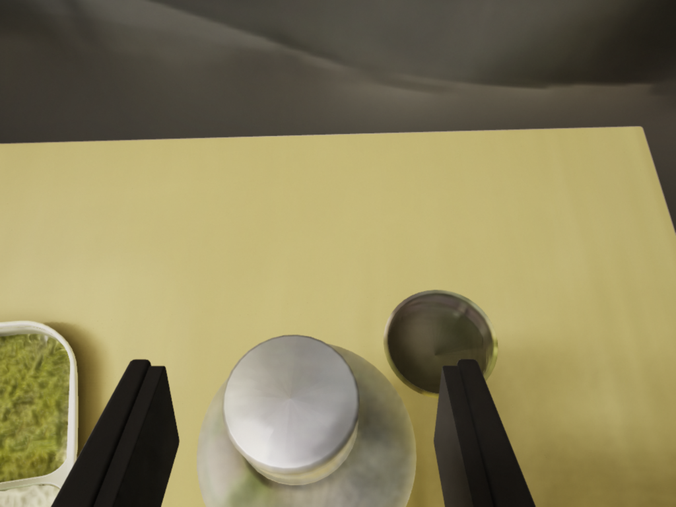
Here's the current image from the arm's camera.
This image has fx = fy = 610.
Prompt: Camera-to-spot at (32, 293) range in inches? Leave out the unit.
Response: 13.8

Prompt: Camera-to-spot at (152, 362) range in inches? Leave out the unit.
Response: 13.1

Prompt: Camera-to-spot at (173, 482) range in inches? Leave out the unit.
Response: 11.9

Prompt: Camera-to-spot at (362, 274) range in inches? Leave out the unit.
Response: 14.0

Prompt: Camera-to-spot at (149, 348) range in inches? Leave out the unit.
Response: 13.2

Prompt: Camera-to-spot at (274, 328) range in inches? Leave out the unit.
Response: 13.4

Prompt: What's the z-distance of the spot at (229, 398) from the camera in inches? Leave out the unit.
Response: 5.0

